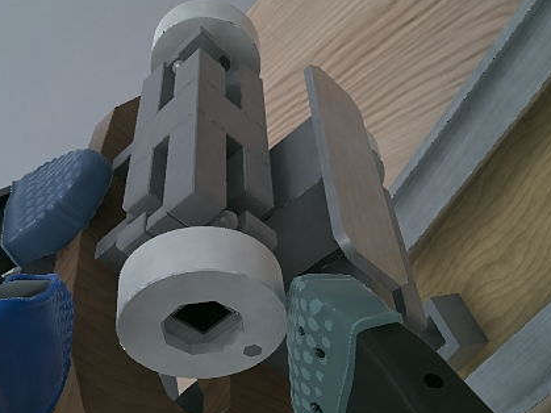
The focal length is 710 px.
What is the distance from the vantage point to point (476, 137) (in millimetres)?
304

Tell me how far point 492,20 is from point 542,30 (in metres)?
0.063

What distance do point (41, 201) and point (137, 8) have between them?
41.48 inches

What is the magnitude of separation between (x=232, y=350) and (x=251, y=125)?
60mm

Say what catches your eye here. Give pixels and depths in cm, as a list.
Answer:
- white wheel (180, 274): 12.0 cm

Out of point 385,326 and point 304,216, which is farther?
point 304,216

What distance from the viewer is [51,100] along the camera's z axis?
118.9cm

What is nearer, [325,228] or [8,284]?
[8,284]

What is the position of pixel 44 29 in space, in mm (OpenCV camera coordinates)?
(-372, -285, 1105)

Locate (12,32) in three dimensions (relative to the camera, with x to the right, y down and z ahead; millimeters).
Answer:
(-416, -276, 1085)

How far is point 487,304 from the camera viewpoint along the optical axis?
33.9cm

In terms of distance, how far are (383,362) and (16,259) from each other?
0.101 m

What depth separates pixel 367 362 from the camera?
0.104 m

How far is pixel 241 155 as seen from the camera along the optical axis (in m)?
0.160

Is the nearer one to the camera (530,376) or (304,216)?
(304,216)

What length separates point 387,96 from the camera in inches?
15.98

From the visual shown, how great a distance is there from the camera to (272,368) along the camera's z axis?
0.196 metres

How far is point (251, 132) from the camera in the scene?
17.0 centimetres
